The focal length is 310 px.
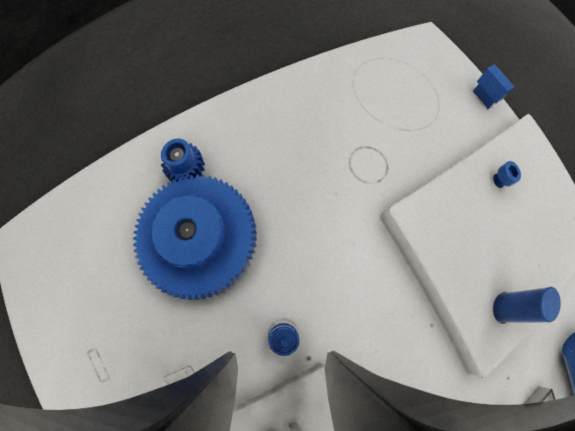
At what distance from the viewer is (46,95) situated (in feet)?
0.61

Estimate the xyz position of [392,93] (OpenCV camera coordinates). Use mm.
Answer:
(69, -79, 182)

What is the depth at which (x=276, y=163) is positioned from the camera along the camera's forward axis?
6.50 inches

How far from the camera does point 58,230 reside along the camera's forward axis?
5.89 inches

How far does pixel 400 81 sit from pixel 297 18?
0.317 feet

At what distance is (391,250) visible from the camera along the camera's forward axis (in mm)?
154

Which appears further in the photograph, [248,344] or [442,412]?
[248,344]

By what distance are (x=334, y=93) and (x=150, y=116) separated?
0.12m

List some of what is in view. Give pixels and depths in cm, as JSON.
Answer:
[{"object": "blue stepped cylinder", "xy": [277, 341], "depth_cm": 12.7}, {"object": "small blue fastener", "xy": [512, 170], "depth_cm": 14.3}, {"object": "blue peg", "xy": [548, 308], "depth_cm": 9.7}, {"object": "blue rectangular block", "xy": [494, 85], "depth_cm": 16.5}, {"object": "large blue gear", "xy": [213, 218], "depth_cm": 13.4}]

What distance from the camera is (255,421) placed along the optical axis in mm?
120

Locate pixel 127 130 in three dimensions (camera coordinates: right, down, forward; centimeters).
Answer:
(-10.3, -5.5, 17.6)

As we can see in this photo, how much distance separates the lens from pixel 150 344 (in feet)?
0.45

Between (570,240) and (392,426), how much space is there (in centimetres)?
19.8

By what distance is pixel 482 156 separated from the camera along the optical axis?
156mm

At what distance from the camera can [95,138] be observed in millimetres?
174

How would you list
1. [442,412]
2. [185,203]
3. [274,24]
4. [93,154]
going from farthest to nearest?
1. [274,24]
2. [93,154]
3. [185,203]
4. [442,412]

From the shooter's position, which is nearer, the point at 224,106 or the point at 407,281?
the point at 407,281

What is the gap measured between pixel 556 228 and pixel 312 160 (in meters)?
0.17
